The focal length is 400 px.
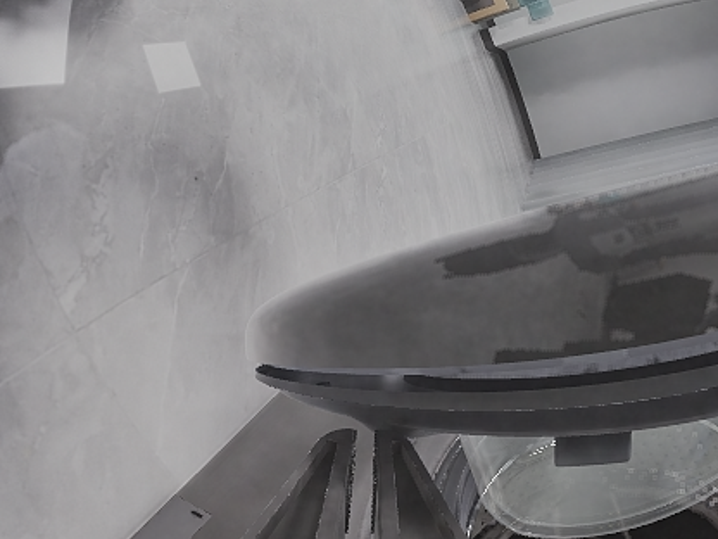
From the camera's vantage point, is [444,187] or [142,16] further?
[444,187]

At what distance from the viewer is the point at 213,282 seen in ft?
1.71

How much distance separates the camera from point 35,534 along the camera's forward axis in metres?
0.26

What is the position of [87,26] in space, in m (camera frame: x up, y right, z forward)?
(0.310, -0.355, 0.369)

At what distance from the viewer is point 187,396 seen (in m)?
0.46

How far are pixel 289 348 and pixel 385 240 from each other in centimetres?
84.2

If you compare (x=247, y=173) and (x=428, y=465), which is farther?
(x=247, y=173)

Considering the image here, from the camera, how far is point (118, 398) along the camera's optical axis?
0.38m

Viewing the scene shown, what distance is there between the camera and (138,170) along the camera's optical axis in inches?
17.30

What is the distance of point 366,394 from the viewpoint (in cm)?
7.9

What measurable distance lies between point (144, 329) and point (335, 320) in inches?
16.90

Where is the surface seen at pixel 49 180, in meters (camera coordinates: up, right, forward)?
(0.091, -0.338, 0.339)

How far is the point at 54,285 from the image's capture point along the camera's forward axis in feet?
1.11

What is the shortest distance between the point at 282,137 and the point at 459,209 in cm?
90.6

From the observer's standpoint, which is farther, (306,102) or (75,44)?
(306,102)

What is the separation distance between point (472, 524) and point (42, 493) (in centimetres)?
44.0

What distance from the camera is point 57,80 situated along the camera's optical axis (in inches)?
13.48
